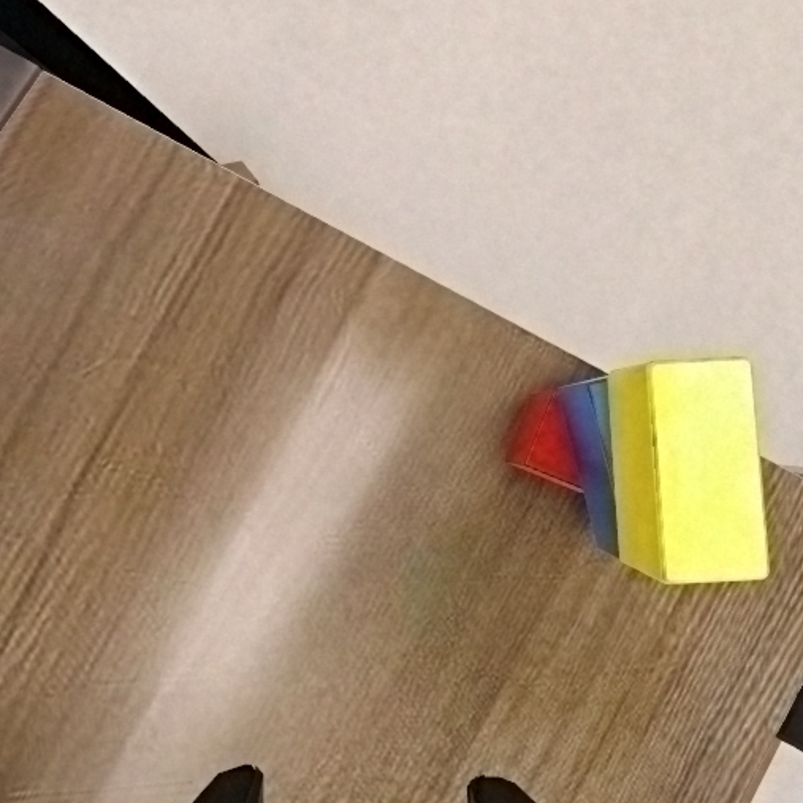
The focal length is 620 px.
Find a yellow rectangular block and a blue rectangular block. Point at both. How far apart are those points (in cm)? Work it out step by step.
Yellow rectangular block: pixel (685, 411), depth: about 16.9 cm
Blue rectangular block: pixel (597, 485), depth: about 20.9 cm
Difference in the image plane: about 2.7 cm
Depth difference = 20.9 - 16.9 = 4.0 cm
Distance = sqrt(difference in the image plane^2 + depth difference^2) = sqrt(2.7^2 + 4.0^2) = 4.8 cm
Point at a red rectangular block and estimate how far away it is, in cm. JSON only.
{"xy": [547, 431], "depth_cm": 22.7}
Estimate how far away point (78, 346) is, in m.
0.26
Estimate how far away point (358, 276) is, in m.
0.26
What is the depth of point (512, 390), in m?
0.26
